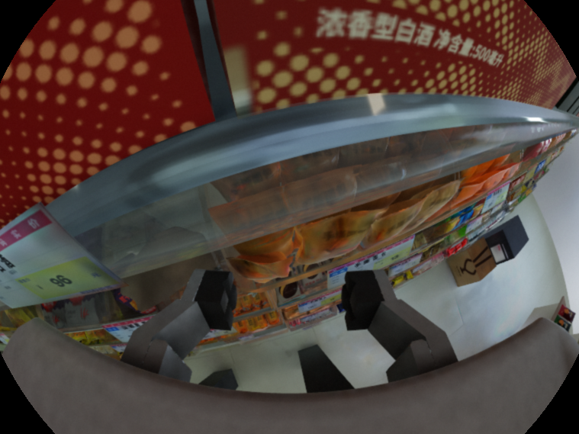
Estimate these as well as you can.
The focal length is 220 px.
Distance of the cardboard box at [460, 265] relative to the snack packet at [266, 262]?
Answer:
1847 millimeters
From where this photo was taken, how far away is the snack packet at [266, 262]?
Answer:
157 millimeters
How far from the camera would you say the cardboard box at [460, 265] is?
Answer:
1347 millimeters
Does pixel [122, 329] appear closer to the camera than pixel [165, 281] in this picture? Reply YES or NO.
Answer:
YES
Tell me the distance from the viewpoint to pixel [129, 30].
Answer:
19 millimeters
How far into the scene is pixel [239, 325], counting from the camera?
Answer:
694 millimeters
Farther one, pixel [425, 268] or pixel [373, 14]?
Answer:
Pixel [425, 268]
